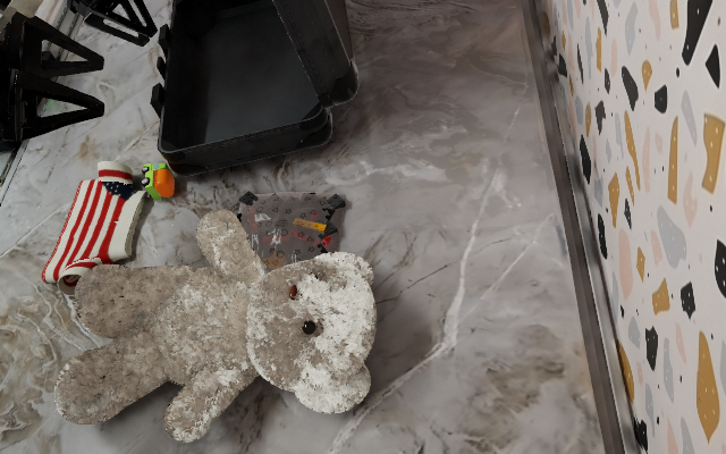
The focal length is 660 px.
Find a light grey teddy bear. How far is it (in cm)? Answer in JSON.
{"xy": [324, 313], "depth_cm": 58.9}
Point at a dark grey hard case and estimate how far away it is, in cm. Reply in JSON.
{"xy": [303, 52], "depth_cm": 69.7}
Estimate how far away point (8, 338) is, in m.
0.751
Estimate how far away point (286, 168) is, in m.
0.813
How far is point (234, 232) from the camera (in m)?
0.648
